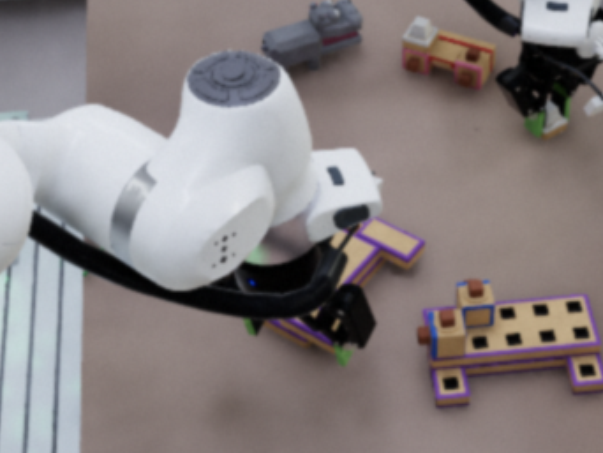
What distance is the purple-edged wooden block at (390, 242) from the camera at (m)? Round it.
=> 1.6 m
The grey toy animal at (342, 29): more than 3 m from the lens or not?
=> no
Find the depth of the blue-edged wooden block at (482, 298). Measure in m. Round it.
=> 1.5 m
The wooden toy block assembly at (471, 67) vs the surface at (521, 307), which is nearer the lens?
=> the surface at (521, 307)
